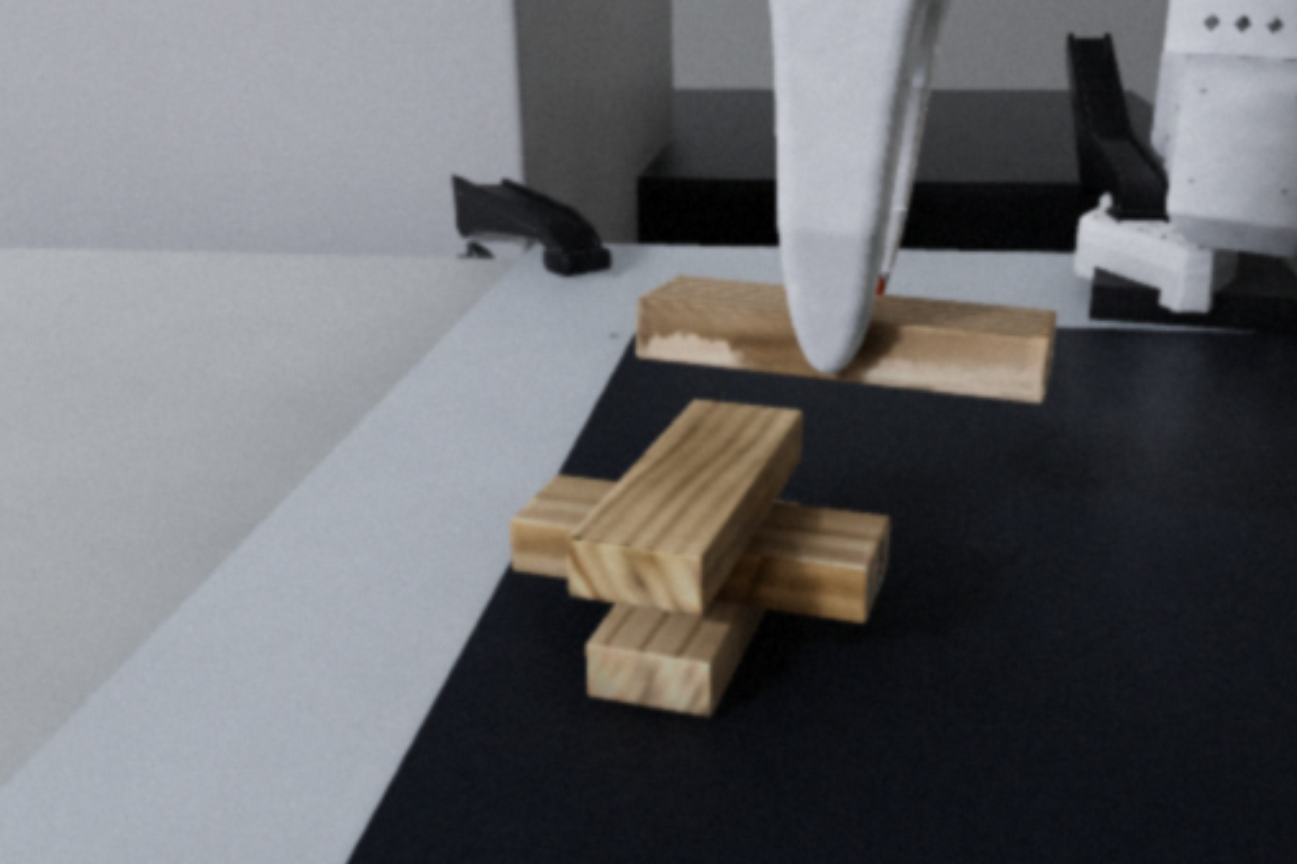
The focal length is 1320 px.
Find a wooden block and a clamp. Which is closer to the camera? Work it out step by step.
Wooden block: at (726, 311), depth ~ 20.8 cm
Clamp: at (588, 252), depth ~ 47.3 cm
Compare the depths: 20.8 < 47.3
Closer to the camera: wooden block
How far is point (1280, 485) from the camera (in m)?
0.293
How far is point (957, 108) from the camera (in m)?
1.046
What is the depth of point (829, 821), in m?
0.188
